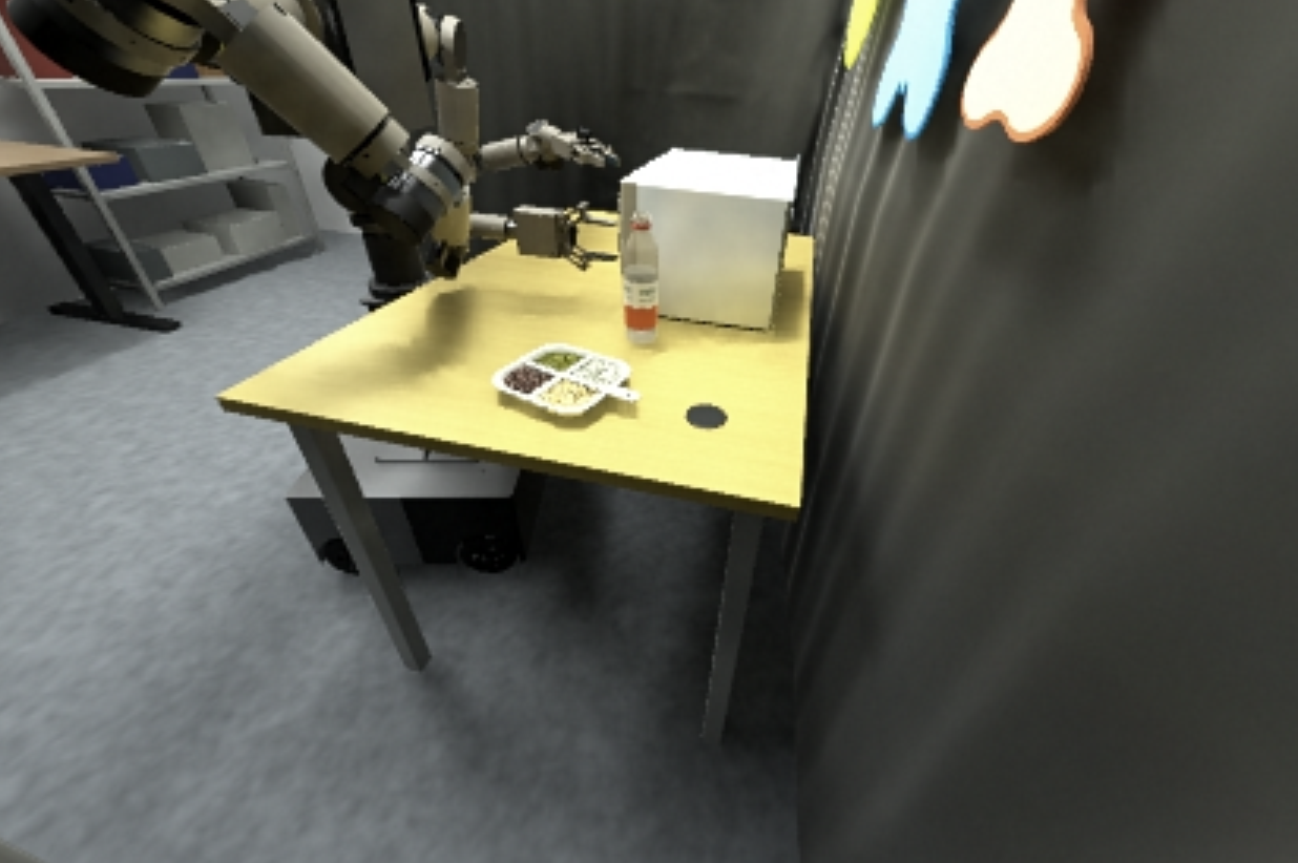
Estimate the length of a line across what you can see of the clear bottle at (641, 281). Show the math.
Physical size ≈ 21.0 cm
Endpoints: (641, 214), (641, 342)
Apparent size = 342 - 214 = 128 px
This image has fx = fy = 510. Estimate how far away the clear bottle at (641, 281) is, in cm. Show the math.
Depth = focal length * physical size / apparent size = 510 * 21.0 / 128 = 83.7 cm
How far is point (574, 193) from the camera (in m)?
2.012
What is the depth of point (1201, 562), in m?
0.213
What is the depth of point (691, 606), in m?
1.318
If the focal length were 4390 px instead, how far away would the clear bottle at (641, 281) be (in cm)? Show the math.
Depth = focal length * physical size / apparent size = 4390 * 21.0 / 128 = 720.2 cm
